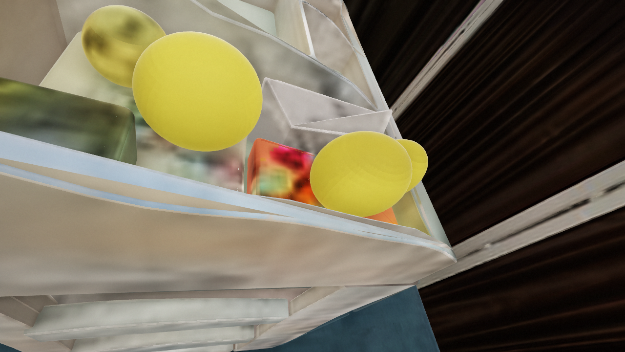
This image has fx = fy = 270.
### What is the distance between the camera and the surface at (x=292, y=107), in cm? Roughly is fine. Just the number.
10

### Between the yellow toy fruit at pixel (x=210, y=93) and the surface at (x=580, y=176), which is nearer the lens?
yellow toy fruit at pixel (x=210, y=93)

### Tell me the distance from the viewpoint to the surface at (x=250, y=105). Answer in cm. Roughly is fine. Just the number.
7

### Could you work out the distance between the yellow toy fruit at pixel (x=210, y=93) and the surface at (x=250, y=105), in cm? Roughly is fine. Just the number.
1

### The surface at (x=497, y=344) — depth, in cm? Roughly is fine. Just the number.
50

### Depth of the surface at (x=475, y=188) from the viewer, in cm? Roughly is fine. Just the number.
56

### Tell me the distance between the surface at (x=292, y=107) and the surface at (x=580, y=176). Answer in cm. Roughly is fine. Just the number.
51

